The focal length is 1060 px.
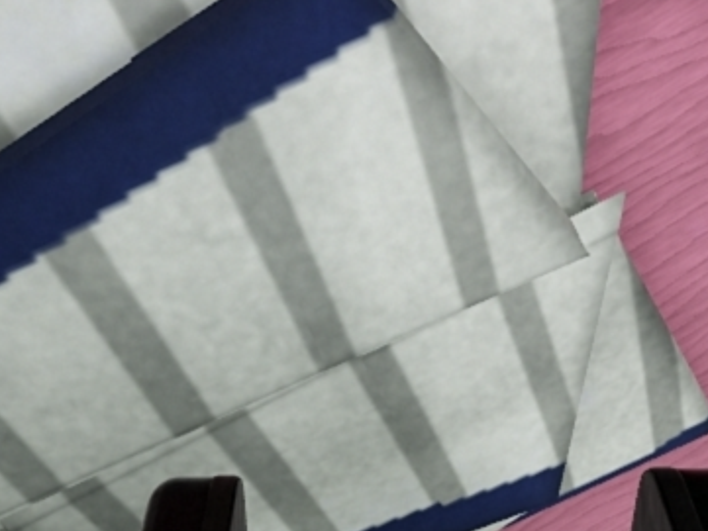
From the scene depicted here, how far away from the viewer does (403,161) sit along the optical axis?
5.91 inches

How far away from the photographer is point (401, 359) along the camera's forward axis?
17.7cm

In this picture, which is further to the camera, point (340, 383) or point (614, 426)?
point (614, 426)

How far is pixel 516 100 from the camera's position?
15.5 centimetres

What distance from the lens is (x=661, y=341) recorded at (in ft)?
0.671

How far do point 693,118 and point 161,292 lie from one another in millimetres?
94

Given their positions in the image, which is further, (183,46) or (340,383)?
(340,383)

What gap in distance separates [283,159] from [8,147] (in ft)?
0.114

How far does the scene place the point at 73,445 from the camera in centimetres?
16.6

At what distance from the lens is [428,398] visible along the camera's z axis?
7.34 inches

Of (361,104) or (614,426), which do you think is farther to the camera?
(614,426)

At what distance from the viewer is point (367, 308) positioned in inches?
6.57

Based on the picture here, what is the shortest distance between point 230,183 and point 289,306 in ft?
0.086

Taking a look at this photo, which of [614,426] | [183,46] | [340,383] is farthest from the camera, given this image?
[614,426]

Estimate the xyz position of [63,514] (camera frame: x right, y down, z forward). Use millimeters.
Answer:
(-48, 41, 176)

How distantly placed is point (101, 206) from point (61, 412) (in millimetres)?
39

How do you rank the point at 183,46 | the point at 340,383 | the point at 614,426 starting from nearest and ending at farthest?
the point at 183,46, the point at 340,383, the point at 614,426

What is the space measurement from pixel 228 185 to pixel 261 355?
3.4cm

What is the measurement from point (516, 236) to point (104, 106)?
0.224 ft

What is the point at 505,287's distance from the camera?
174 mm

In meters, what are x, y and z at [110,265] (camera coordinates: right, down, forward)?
(-0.033, 0.000, 0.146)

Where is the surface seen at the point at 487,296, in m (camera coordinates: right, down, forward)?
(0.022, 0.005, 0.174)

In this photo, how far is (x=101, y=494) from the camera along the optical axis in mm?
176
